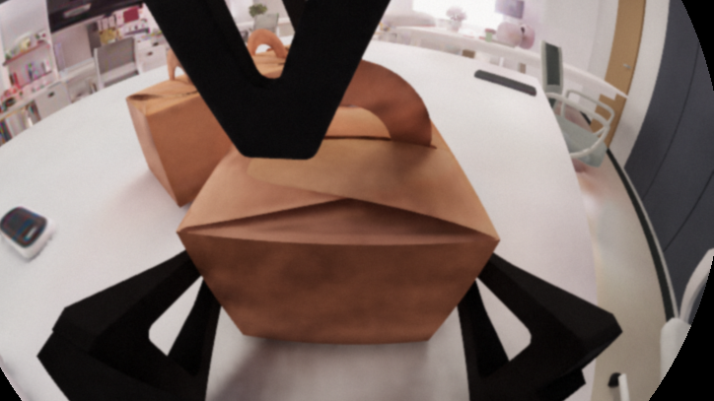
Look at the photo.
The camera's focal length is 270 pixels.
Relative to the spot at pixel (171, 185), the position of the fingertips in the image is lower.
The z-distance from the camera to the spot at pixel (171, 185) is 179 mm.
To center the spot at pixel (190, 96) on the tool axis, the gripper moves 110 mm left and 45 mm up.
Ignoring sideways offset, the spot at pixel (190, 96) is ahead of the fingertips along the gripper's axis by 95 mm.
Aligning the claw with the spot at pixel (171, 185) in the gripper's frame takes 130 mm left and 17 mm down.
